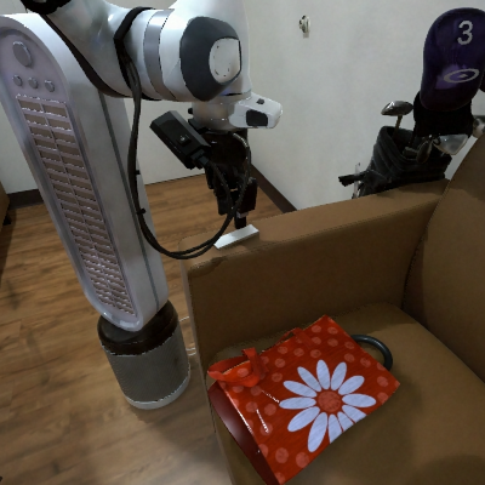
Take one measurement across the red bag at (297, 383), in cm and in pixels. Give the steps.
True span ≈ 28.9 cm
Edge pixels: (232, 437), (352, 339)
Span in the image = √((352 - 232)² + (437 - 339)²) = 155 px
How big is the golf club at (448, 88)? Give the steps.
True span ≈ 21.2 cm
Edge pixels: (440, 133), (464, 7)
Span in the image = √((464 - 440)² + (133 - 7)²) = 128 px
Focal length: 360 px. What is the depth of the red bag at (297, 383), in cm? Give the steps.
Distance = focal length × true span / span in the image = 360 × 28.9 / 155 = 67.1 cm
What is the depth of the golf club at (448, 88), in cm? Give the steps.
Distance = focal length × true span / span in the image = 360 × 21.2 / 128 = 59.6 cm
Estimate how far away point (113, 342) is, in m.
0.95
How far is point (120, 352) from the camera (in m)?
0.96
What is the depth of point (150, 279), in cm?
89.4
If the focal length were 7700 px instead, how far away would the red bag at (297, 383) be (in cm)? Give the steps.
Distance = focal length × true span / span in the image = 7700 × 28.9 / 155 = 1435.7 cm
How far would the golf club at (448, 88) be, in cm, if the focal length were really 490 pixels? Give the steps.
Distance = focal length × true span / span in the image = 490 × 21.2 / 128 = 81.2 cm
